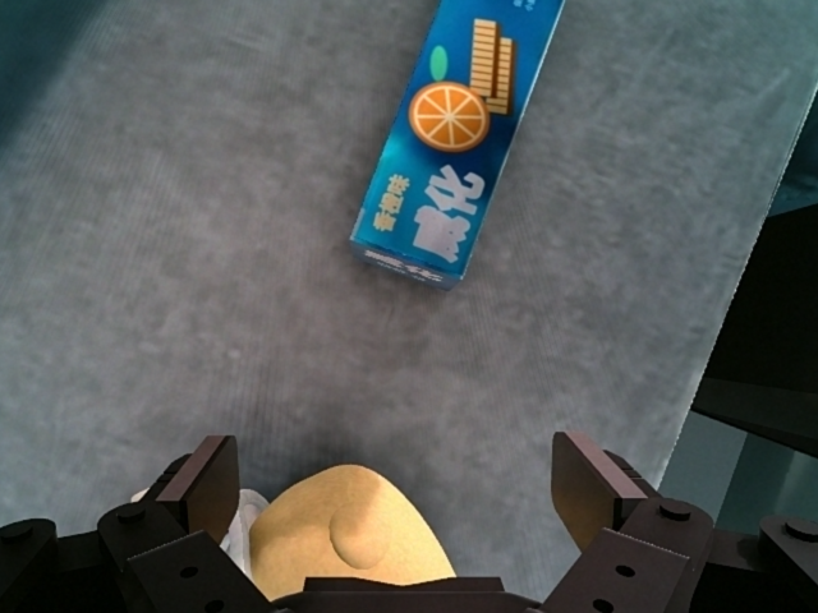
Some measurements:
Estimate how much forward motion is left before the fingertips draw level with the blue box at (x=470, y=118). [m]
approximately 0.112 meters
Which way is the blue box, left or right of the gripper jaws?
right
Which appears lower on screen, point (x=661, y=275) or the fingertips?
the fingertips
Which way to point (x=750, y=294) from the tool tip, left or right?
right
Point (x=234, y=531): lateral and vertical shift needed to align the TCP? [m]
left 0.060 meters / down 0.054 meters
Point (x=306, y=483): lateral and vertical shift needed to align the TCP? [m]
left 0.037 meters / down 0.052 meters
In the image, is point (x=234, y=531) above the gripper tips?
no
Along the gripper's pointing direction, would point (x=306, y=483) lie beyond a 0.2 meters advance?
no
